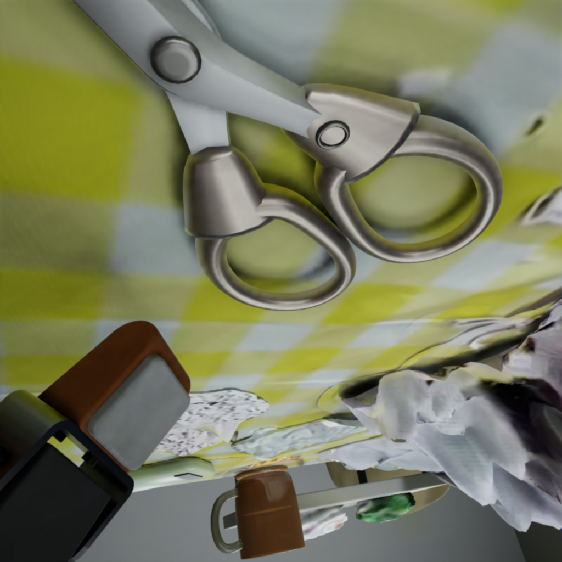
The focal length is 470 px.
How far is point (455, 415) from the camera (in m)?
0.304
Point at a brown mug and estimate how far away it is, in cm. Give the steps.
Position in the image: (256, 506)
Opposite edges: (210, 521), (298, 505)
Size in the image = √((298 − 210)² + (521 − 505)²) = 89 px
Actual size ≈ 10.5 cm
Distance = focal length × actual size ÷ size in the image = 470 × 10.5 ÷ 89 = 55.4 cm
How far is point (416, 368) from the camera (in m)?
0.286
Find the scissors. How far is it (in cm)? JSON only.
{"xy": [173, 31], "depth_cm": 6.7}
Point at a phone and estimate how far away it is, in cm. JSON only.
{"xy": [175, 471], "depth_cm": 41.1}
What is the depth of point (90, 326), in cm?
16.1
